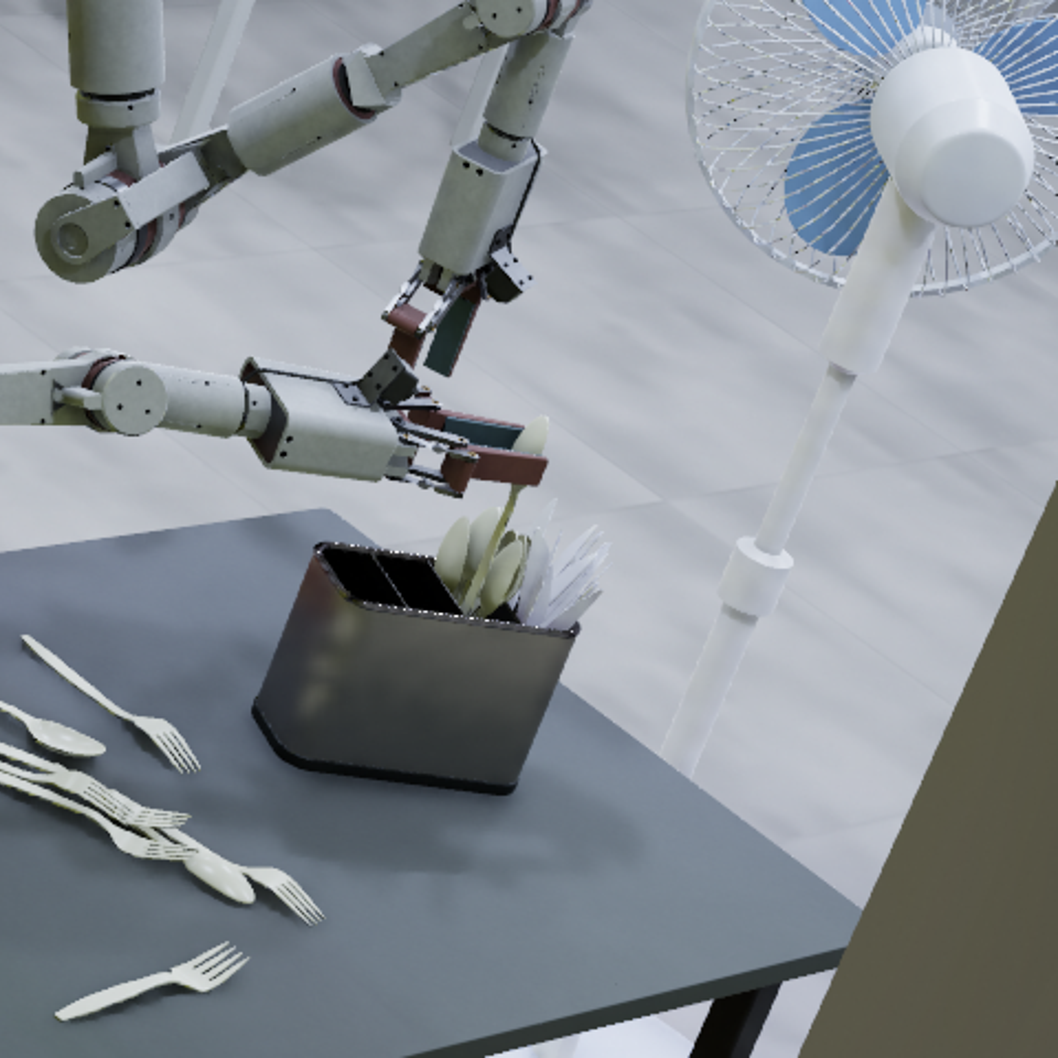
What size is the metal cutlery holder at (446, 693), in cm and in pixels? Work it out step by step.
Real size ≈ 18.7 cm
Edges: (284, 630), (537, 729)
Size in the image = √((537 − 284)² + (729 − 630)²) = 272 px
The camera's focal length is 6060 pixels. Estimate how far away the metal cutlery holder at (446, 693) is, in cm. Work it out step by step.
Depth = focal length × real size ÷ size in the image = 6060 × 18.7 ÷ 272 = 416.6 cm
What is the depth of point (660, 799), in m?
4.20
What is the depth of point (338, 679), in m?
4.02
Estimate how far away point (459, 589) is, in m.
4.10
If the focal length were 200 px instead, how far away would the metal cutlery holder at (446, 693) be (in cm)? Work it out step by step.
Depth = focal length × real size ÷ size in the image = 200 × 18.7 ÷ 272 = 13.8 cm
